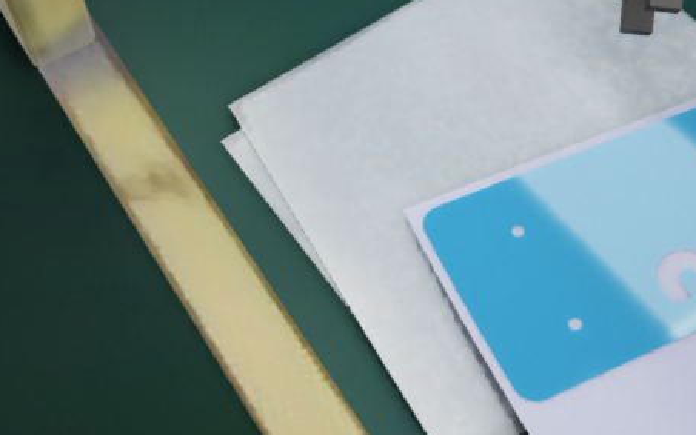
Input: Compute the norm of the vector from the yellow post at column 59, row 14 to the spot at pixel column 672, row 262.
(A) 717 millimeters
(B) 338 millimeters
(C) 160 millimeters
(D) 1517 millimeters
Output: B
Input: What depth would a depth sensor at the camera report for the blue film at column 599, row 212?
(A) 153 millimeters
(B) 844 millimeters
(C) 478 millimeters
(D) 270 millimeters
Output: C
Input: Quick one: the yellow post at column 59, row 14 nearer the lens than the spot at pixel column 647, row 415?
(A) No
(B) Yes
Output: A
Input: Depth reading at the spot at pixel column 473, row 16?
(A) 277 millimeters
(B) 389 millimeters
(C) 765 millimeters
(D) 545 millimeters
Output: D
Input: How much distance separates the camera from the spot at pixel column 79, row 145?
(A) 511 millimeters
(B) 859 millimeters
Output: A
